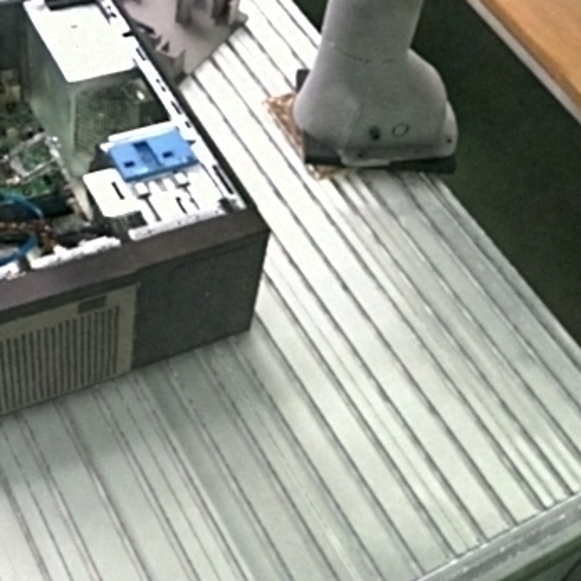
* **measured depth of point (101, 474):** 40.4 in
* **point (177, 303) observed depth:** 41.1 in
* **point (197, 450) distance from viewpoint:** 41.6 in
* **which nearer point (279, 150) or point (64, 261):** point (64, 261)
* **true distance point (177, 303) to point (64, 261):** 5.0 in
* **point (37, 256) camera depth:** 46.2 in
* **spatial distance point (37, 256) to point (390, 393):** 16.7 in
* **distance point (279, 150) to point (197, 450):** 18.6 in
